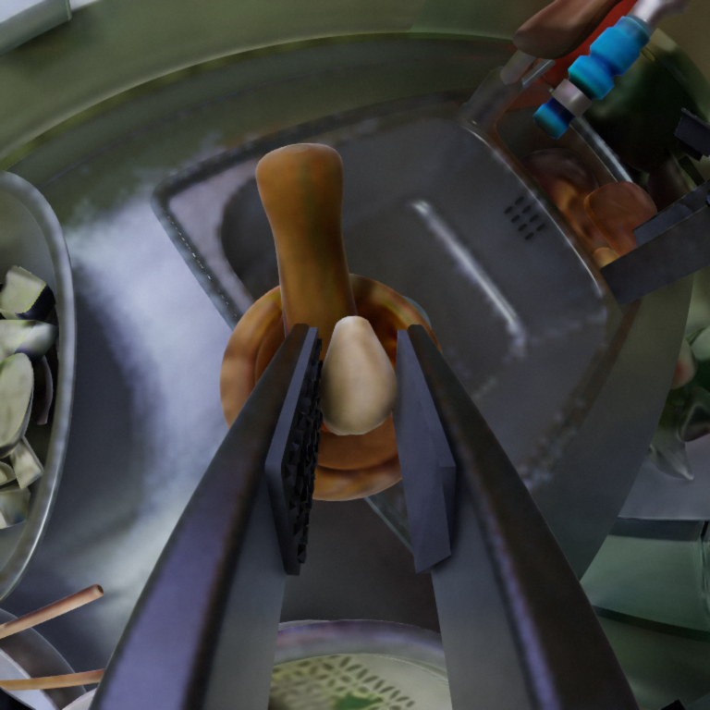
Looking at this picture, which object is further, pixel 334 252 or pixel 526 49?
pixel 526 49

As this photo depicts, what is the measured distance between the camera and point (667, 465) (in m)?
0.643

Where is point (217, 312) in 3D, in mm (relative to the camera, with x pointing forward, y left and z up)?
(219, 88, 27)

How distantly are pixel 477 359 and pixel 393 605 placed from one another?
1.113 feet

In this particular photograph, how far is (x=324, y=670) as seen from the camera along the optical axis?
17.1 centimetres

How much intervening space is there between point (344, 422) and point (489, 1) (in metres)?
0.605

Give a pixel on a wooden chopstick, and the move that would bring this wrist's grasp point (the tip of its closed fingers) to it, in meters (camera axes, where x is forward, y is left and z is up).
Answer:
(94, 673), offset (-0.003, 0.119, -0.141)

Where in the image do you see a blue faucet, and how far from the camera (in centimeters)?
(553, 122), 18.9 centimeters

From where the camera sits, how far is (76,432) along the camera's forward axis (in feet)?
0.568

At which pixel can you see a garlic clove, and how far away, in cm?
(345, 378), 7.7 cm

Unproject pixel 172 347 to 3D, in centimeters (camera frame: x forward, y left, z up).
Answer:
(20.5, 11.3, 0.5)

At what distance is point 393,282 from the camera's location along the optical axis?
45.7cm

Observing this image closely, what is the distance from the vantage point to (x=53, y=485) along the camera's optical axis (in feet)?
0.353

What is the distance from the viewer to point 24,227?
0.146 metres

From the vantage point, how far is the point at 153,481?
0.599ft

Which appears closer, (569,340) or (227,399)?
(227,399)

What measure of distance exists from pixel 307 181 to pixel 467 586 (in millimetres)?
89

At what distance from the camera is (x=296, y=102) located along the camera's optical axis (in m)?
0.286

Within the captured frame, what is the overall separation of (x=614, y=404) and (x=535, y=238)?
22.2cm
